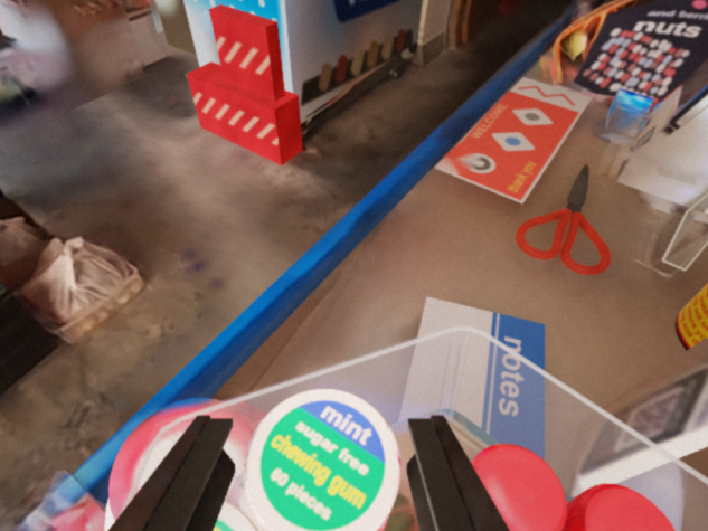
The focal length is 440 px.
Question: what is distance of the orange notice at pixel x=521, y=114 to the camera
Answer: The distance from the camera to the orange notice at pixel x=521, y=114 is 803 mm.

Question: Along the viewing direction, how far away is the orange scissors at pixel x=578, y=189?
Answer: Looking through the camera, the orange scissors at pixel x=578, y=189 is about 652 mm away.

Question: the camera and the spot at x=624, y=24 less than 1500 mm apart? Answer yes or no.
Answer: yes

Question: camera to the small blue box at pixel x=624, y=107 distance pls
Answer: The range from the camera to the small blue box at pixel x=624, y=107 is 748 mm.

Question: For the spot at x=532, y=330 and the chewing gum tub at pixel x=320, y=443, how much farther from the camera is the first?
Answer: The distance from the camera to the spot at x=532, y=330 exceeds that to the chewing gum tub at pixel x=320, y=443 by 346 mm.

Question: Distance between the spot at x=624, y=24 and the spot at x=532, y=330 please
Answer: The real-world distance between the spot at x=624, y=24 and the spot at x=532, y=330 is approximately 664 mm.

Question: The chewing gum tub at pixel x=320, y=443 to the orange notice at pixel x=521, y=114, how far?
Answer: The distance from the chewing gum tub at pixel x=320, y=443 to the orange notice at pixel x=521, y=114 is 800 mm.

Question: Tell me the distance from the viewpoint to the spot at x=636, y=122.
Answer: From where the picture was taken, the spot at x=636, y=122 is about 740 mm away.

